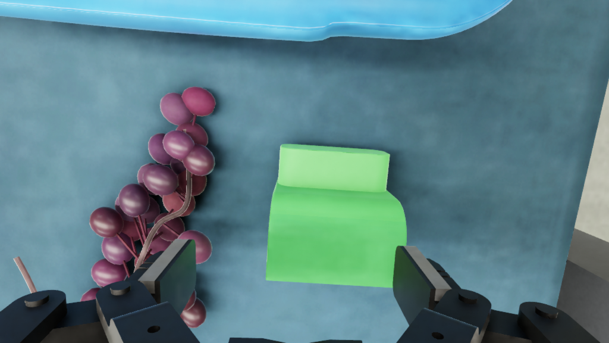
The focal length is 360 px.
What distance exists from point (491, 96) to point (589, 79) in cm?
5.9

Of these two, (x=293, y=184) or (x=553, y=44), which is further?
(x=553, y=44)

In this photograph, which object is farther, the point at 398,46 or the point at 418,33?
the point at 398,46

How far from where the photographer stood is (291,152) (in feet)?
0.611

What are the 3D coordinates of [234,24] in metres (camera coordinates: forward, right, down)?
(0.110, -0.022, -0.045)

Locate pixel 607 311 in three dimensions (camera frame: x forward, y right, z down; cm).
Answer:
(32.3, 27.5, 12.7)

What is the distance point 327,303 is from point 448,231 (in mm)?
91

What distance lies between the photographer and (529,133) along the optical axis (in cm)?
21.7

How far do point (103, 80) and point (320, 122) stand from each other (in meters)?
0.130

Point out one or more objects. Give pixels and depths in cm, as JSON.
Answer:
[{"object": "green block", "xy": [332, 196], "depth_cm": 17.4}, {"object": "grapes", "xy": [192, 164], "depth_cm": 19.3}]

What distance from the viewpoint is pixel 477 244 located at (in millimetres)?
228

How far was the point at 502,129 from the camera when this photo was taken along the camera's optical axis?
0.217m

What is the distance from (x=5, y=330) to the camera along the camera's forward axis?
0.079 m

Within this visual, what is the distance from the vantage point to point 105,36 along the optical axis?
20.4 centimetres

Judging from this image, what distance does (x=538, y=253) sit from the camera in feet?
0.754

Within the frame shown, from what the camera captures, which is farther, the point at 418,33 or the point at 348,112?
the point at 348,112

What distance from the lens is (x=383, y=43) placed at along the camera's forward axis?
207mm

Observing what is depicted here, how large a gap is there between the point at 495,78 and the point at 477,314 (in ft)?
0.542
